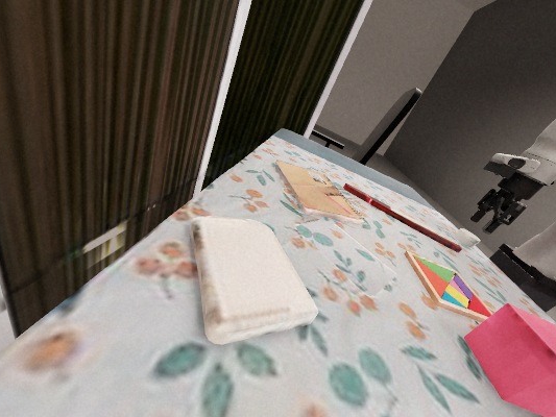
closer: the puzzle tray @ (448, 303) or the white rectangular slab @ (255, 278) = white rectangular slab
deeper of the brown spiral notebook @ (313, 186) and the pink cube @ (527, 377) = brown spiral notebook
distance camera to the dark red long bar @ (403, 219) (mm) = 568
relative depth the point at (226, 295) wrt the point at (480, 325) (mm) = -77
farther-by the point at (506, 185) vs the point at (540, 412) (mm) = 337
